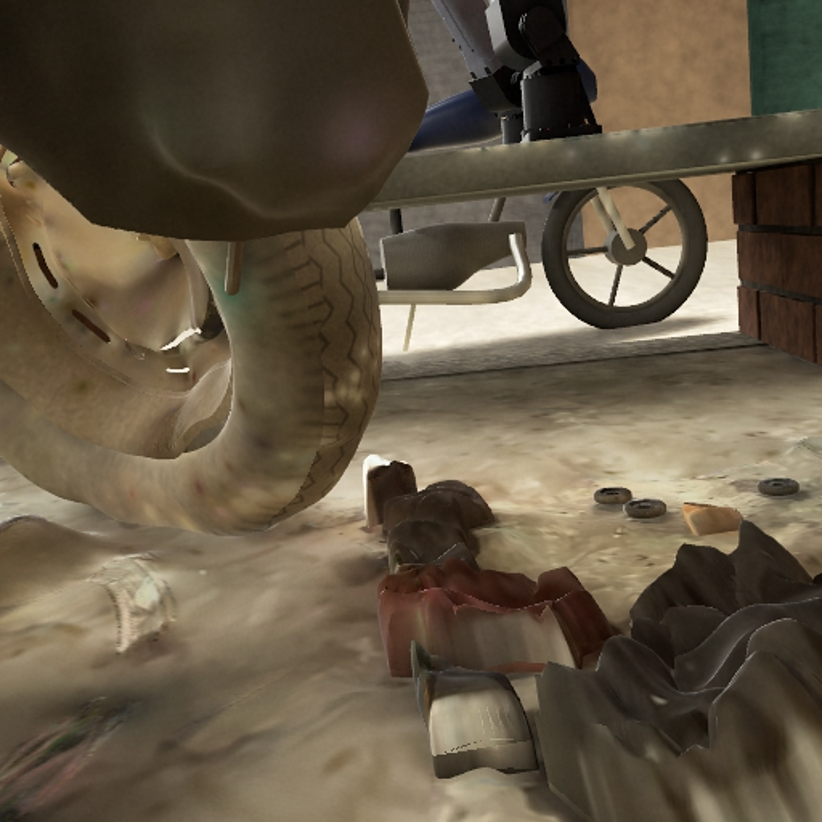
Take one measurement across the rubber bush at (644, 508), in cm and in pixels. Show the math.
Physical size ≈ 2.9 cm
Opposite edges: (622, 508), (666, 508)
Size in the image = 666 - 622 = 44 px
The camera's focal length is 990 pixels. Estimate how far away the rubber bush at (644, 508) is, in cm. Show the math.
Distance from the camera = focal length × physical size / size in the image = 990 × 2.9 / 44 = 65.2 cm
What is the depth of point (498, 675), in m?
0.417
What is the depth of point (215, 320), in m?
0.704
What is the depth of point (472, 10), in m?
1.359
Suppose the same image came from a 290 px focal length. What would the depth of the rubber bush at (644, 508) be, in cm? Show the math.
Distance from the camera = focal length × physical size / size in the image = 290 × 2.9 / 44 = 19.1 cm
